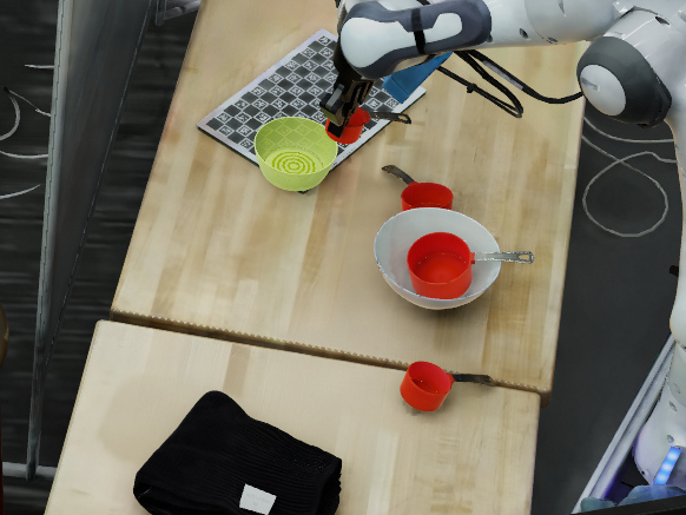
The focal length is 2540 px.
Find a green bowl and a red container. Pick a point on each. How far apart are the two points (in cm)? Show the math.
Green bowl: pixel (299, 164), depth: about 361.7 cm
Red container: pixel (363, 118), depth: about 355.7 cm
Offset across the image: about 11.1 cm
Depth offset = 361.7 - 355.7 = 6.0 cm
Total distance = sqrt(offset across the image^2 + depth offset^2) = sqrt(11.1^2 + 6.0^2) = 12.6 cm
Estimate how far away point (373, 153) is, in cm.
367.3
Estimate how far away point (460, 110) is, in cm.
376.2
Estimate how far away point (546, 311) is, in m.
3.486
